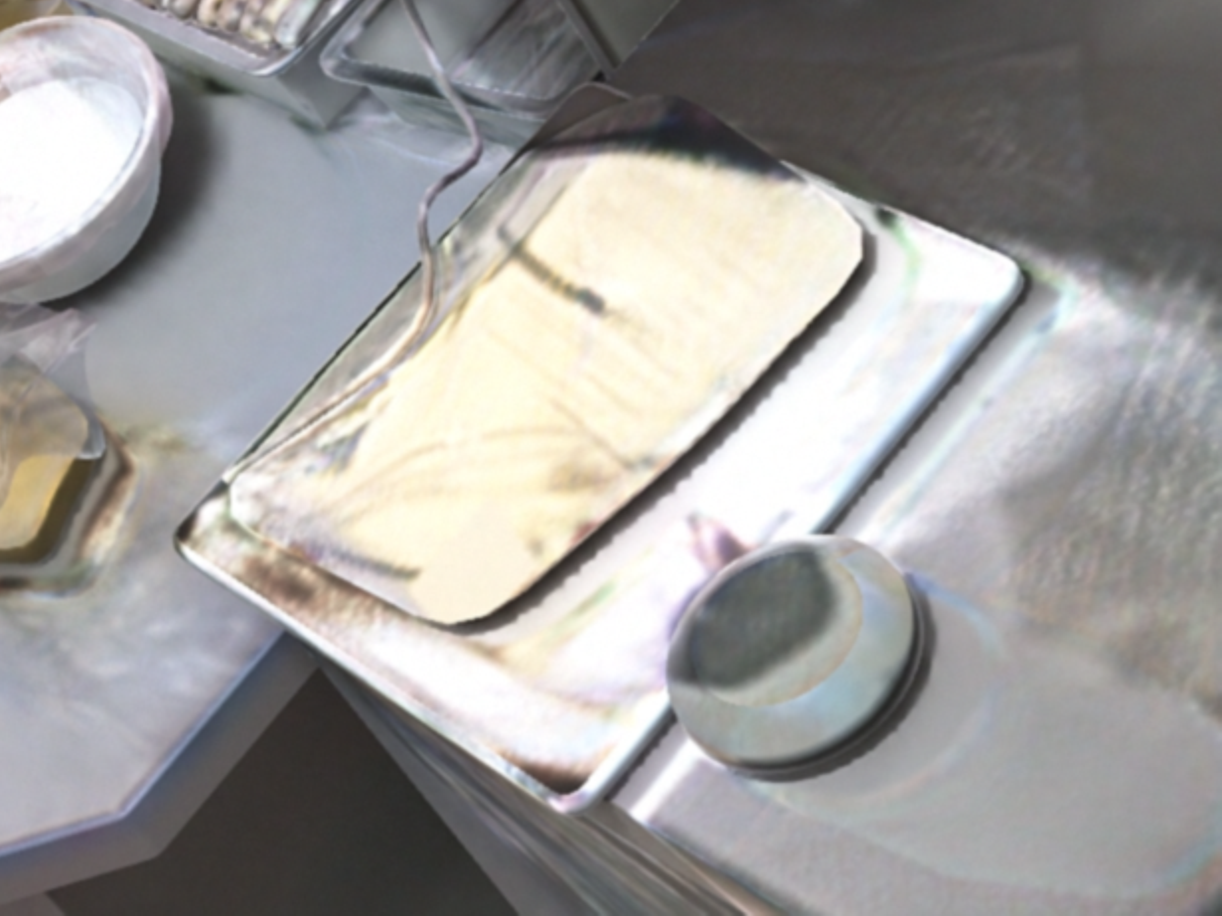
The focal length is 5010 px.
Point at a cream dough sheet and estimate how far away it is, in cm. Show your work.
Position in the image: (545, 283)
Edges: (343, 577), (754, 145)
Span in the image = √((754 - 343)² + (577 - 145)²) = 596 px
Real span ≈ 25.4 cm
Distance = focal length · real span / span in the image = 5010 · 25.4 / 596 = 213.5 cm
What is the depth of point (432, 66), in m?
2.34
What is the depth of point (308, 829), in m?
2.44
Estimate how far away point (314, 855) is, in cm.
245.4
